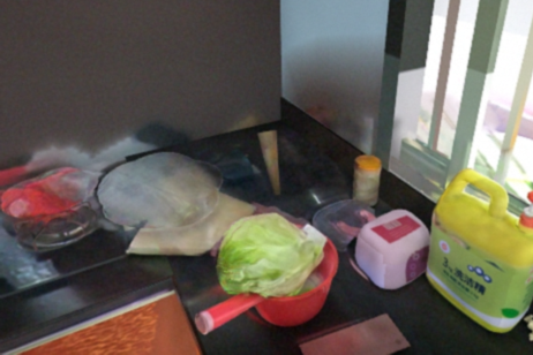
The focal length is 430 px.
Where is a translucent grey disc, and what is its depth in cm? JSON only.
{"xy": [181, 181], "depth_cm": 110.3}
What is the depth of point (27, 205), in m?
1.079
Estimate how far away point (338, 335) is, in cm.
79.7
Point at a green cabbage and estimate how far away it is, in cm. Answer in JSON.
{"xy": [257, 249], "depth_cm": 76.2}
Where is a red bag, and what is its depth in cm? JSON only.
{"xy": [37, 201], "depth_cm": 109.1}
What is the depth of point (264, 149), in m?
1.195
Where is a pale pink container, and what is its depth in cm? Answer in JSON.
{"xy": [382, 249], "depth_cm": 89.0}
